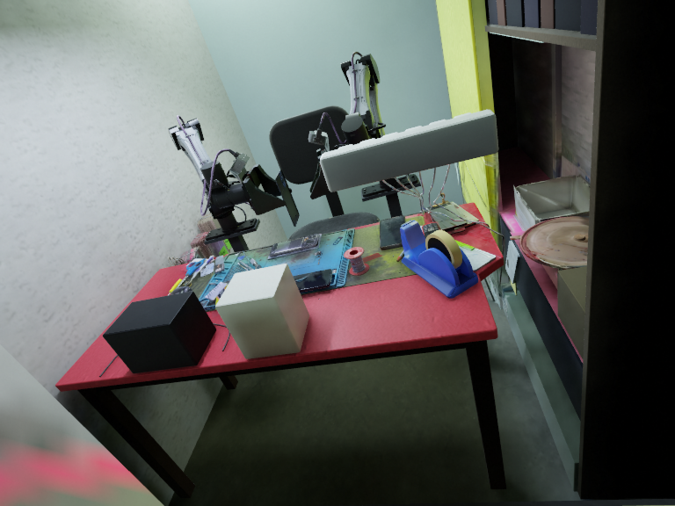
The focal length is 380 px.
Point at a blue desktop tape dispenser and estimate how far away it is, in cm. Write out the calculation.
Location: (449, 276)
Edges: (400, 233), (471, 287)
Size in the image = sqrt((471 - 400)^2 + (287 - 233)^2) = 89 px
Actual size: about 20.4 cm
Depth = focal length * actual size / size in the image = 380 * 20.4 / 89 = 87.1 cm
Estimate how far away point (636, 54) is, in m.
0.437
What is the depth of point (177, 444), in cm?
132.9
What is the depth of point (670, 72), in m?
0.442
